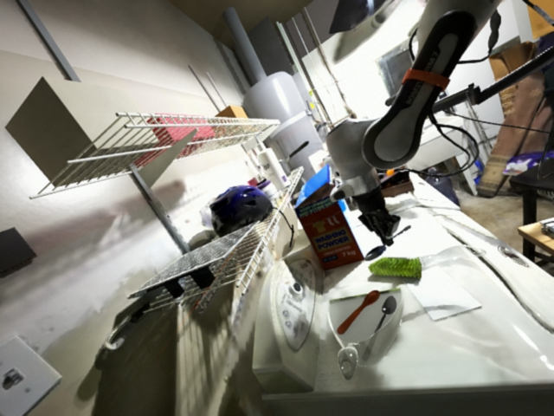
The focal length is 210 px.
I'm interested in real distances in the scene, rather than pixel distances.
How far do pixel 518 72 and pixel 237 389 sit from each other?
1.225 m

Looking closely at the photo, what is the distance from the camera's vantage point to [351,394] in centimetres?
42.3

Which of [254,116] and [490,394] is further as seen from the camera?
[254,116]

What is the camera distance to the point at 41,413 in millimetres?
345

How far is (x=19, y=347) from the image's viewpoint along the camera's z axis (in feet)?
1.140

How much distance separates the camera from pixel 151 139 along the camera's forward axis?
0.535 meters

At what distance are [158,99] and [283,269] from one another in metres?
0.898

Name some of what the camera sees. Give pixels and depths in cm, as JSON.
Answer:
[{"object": "checkered board", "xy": [196, 274], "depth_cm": 44.2}, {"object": "detergent box", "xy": [336, 222], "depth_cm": 73.2}, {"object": "paper slip", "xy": [454, 297], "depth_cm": 48.3}, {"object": "green brush", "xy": [408, 263], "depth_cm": 60.1}]

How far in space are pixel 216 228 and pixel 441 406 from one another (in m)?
0.675

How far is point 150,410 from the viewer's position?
0.469 m

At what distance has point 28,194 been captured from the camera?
43.7cm

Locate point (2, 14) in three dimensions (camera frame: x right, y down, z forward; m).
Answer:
(-0.688, -0.484, 0.525)

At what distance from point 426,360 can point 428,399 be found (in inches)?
2.34

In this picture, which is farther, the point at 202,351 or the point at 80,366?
the point at 202,351

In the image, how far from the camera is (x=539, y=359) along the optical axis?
1.100 ft

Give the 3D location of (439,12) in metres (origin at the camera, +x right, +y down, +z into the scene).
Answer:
(0.268, -0.322, 0.346)

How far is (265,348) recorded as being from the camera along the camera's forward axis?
0.500 m

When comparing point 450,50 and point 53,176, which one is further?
point 53,176
